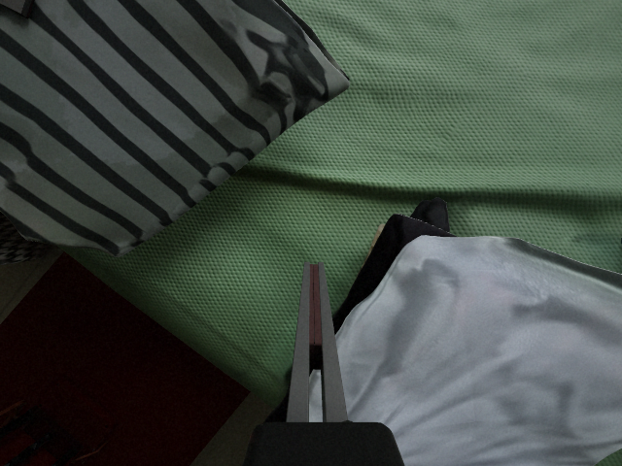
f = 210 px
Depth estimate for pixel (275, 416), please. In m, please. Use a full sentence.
The camera sees pixel (275, 416) at a depth of 0.228 meters.
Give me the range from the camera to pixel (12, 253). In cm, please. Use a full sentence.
From the viewpoint of this photo, pixel (12, 253) is 65.1 centimeters away.
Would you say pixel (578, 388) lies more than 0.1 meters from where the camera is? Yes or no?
yes
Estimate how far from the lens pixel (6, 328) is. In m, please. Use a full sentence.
Pixel (6, 328) sits 0.503 meters from the camera.
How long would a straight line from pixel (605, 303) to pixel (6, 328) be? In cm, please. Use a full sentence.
The straight-line distance between pixel (605, 303) and pixel (6, 328) is 105.0 centimeters.
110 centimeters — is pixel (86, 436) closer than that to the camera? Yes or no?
yes
